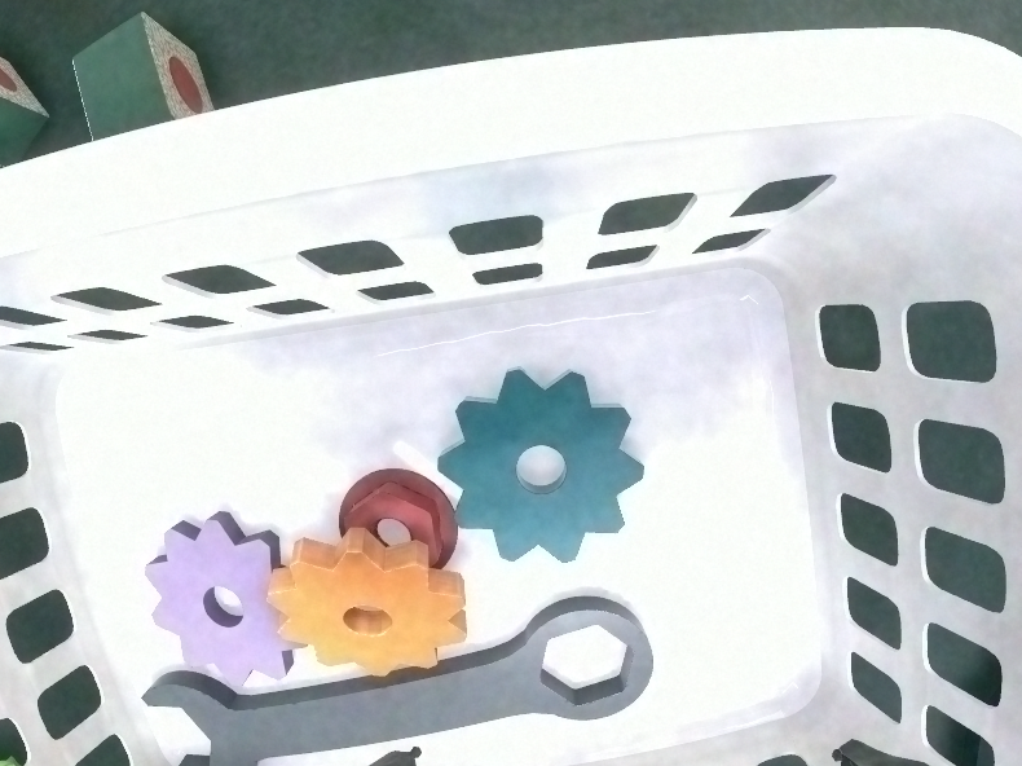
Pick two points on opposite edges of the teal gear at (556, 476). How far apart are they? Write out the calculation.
Real span ≈ 5.3 cm
Endpoints: (458, 405), (623, 525)
Span in the image = sqrt((623 - 458)^2 + (525 - 405)^2) = 204 px
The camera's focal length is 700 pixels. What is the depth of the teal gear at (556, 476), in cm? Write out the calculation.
Distance from the camera = focal length * real span / span in the image = 700 * 5.3 / 204 = 18.2 cm
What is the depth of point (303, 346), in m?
0.176
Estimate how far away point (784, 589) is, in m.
0.192
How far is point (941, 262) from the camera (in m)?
0.125
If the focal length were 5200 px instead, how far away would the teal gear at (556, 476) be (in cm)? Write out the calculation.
Distance from the camera = focal length * real span / span in the image = 5200 * 5.3 / 204 = 135.1 cm
